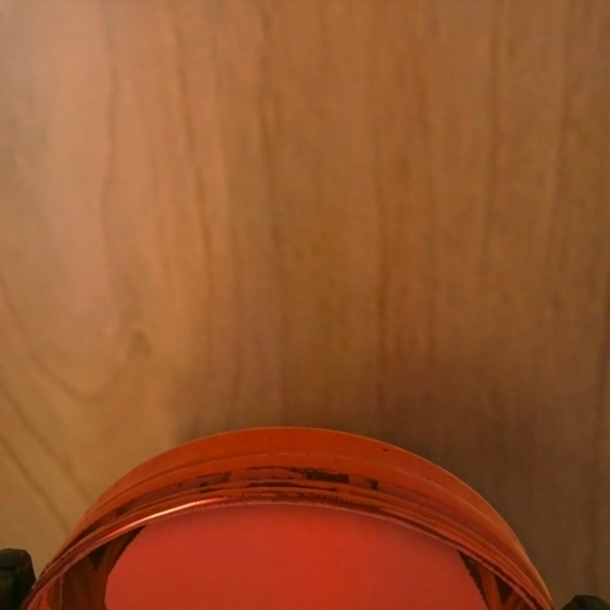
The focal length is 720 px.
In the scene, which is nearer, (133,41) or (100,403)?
(133,41)

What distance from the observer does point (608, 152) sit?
0.101 metres

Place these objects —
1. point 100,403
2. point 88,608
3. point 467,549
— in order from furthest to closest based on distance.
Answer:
point 100,403
point 88,608
point 467,549

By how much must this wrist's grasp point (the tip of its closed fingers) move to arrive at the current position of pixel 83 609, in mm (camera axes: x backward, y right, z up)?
(-1, -27, 1)

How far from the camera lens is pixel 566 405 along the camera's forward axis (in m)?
0.116

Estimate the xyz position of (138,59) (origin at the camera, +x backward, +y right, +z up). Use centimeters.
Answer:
(-9.9, -2.3, 3.4)

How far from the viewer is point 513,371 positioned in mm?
114

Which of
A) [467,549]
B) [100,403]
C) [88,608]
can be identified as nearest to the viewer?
[467,549]

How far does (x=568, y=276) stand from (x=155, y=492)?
69 mm

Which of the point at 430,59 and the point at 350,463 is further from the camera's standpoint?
the point at 430,59

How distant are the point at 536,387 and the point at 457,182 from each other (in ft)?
0.119

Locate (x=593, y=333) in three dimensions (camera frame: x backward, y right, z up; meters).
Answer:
(-0.111, 0.044, -0.004)

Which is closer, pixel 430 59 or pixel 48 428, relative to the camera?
pixel 430 59

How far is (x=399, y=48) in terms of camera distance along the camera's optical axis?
97 millimetres

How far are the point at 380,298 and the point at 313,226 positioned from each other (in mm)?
15

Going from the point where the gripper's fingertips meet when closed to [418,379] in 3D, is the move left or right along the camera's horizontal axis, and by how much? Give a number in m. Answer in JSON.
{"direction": "right", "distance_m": 0.020}

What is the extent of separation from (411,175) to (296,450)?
4.7 centimetres

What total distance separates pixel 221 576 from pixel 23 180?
6.3cm

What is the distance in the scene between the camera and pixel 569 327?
0.111m

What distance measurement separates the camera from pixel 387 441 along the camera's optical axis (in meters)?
0.120

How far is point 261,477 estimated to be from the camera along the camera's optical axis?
7.1 centimetres

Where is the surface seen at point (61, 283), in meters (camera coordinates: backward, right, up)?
(-0.112, -0.038, 0.003)

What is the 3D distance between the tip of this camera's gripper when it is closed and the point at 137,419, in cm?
4.5

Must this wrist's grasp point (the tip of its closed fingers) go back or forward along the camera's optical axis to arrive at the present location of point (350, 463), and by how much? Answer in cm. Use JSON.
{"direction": "back", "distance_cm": 1.9}

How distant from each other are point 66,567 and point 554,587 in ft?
0.306

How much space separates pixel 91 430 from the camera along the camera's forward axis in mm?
122

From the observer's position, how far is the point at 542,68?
9.7 cm
